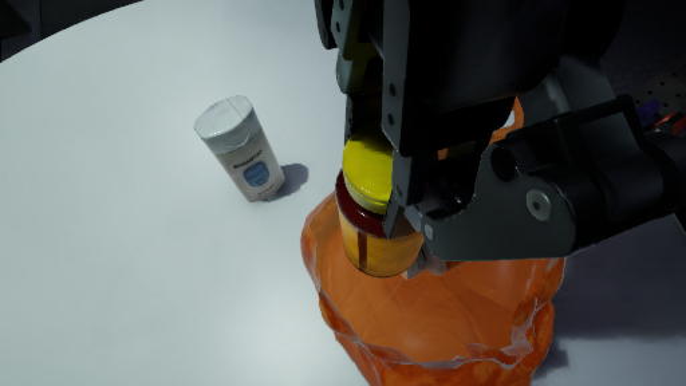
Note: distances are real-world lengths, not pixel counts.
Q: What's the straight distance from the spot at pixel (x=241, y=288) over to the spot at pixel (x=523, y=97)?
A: 0.322 m
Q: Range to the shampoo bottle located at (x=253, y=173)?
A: 0.335 m
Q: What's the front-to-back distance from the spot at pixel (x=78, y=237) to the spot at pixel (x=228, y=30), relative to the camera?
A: 0.113 m
